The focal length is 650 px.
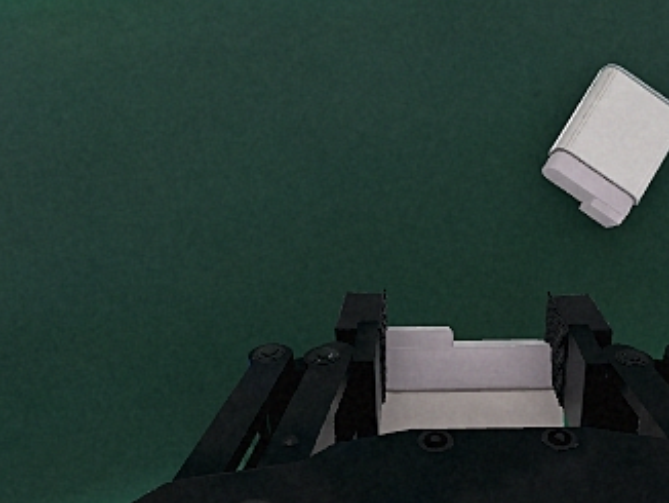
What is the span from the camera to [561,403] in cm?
12.5

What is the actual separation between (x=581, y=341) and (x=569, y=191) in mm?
162

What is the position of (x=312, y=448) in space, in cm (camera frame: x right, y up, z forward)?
(-0.3, -2.7, 9.1)

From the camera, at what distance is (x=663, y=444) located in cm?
8.1

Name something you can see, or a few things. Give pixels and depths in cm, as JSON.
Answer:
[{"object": "rounded rectangular block", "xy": [626, 155], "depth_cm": 24.9}]

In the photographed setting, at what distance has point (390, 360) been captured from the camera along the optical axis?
0.136 meters

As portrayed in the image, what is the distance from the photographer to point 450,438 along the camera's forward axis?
8.6cm

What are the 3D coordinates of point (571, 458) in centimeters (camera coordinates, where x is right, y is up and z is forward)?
(3.0, -2.6, 8.0)

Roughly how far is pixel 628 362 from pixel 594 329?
1.3cm

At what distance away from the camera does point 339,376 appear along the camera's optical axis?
10.8 cm

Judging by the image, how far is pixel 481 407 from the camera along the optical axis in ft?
0.433

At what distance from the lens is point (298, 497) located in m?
0.079

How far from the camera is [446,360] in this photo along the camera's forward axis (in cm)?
13.4

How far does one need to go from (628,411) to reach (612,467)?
35 mm
